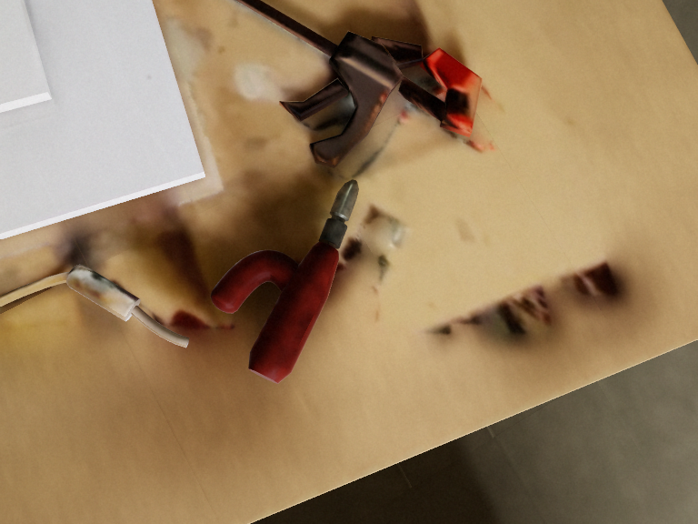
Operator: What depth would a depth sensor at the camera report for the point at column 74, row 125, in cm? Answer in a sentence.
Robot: From the viewpoint of this photo, the point at column 74, row 125 is 91.5 cm away.
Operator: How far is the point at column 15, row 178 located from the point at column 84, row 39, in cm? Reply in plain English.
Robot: Straight-line distance, the point at column 15, row 178 to the point at column 84, row 39: 19.0 cm.
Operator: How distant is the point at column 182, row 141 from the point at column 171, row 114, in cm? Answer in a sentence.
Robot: The distance from the point at column 171, row 114 to the point at column 182, row 141 is 3.7 cm.
